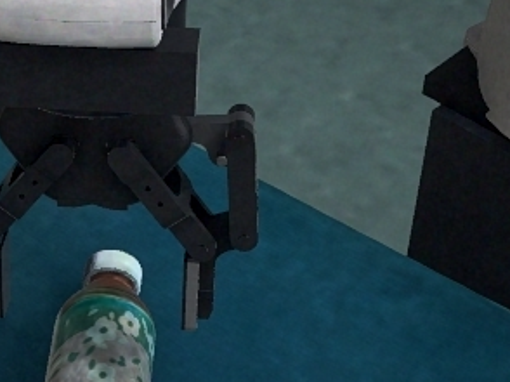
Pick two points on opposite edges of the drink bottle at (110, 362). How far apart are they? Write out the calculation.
Actual size ≈ 5.2 cm
Endpoints: (48, 356), (152, 367)
Apparent size = √((152 - 48)² + (367 - 356)²) = 105 px
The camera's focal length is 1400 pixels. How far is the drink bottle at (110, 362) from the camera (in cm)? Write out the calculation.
Distance from the camera = focal length × actual size / apparent size = 1400 × 5.2 / 105 = 69.3 cm
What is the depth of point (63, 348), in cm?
70.0
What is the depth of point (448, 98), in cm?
90.7
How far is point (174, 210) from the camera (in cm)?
60.0
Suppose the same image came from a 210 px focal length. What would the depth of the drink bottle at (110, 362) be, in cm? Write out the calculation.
Distance from the camera = focal length × actual size / apparent size = 210 × 5.2 / 105 = 10.4 cm
